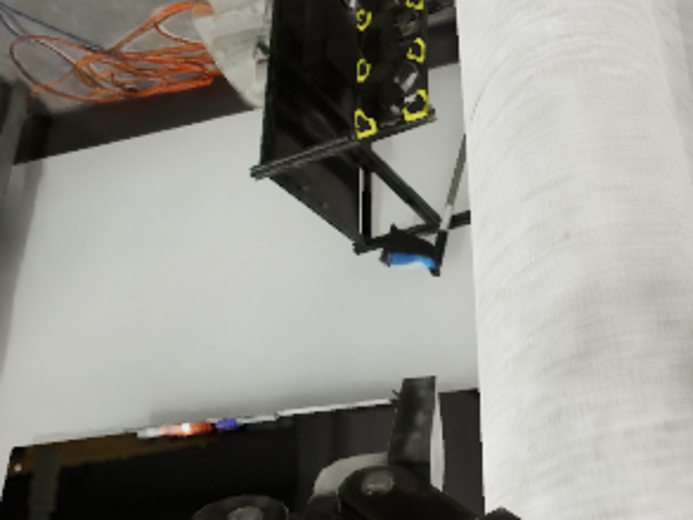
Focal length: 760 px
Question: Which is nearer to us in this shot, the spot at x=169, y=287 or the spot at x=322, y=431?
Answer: the spot at x=322, y=431

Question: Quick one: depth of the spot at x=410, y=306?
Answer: 1.58 m

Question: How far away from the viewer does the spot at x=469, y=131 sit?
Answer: 0.25 m

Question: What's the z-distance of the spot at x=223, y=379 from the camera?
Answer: 1.70 m

